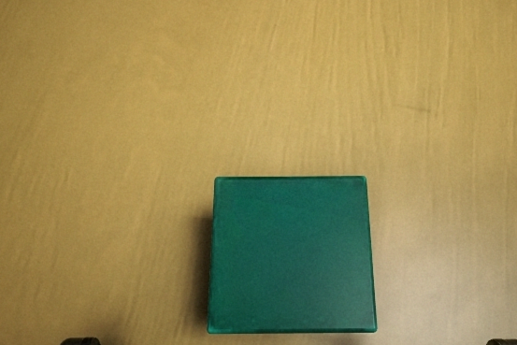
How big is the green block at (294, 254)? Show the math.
Actual size ≈ 5.0 cm
Edge pixels: (210, 254), (372, 254)
Size in pixels = 372 - 210 = 162 px
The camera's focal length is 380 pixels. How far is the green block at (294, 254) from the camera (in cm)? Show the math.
Distance from the camera = focal length * actual size / size in pixels = 380 * 5.0 / 162 = 11.7 cm
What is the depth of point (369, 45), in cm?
20.3
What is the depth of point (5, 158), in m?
0.183
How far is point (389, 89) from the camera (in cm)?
19.4
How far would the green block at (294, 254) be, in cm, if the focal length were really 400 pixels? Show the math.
Distance from the camera = focal length * actual size / size in pixels = 400 * 5.0 / 162 = 12.3 cm
